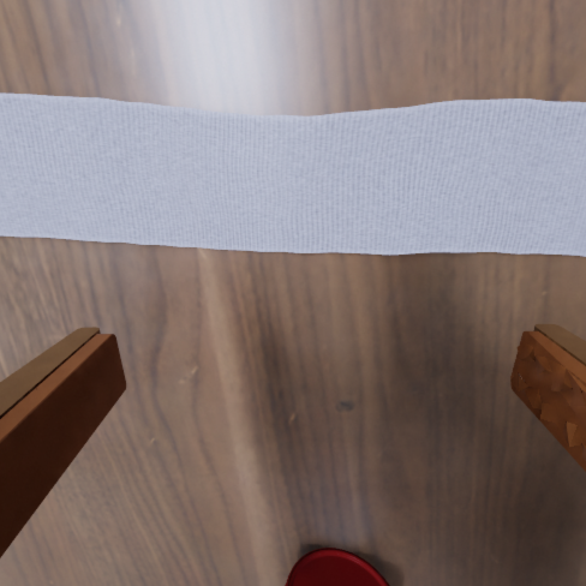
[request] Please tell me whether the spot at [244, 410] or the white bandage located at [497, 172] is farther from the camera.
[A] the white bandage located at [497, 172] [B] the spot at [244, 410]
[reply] B
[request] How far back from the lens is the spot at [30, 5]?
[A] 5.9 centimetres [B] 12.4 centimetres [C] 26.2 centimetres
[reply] B
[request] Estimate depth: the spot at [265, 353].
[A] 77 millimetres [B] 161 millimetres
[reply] B
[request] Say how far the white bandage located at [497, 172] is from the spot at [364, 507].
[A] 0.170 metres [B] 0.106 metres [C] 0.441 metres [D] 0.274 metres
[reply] A
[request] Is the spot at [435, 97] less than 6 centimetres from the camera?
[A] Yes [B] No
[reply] B
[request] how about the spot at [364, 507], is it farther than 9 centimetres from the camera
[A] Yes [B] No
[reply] A
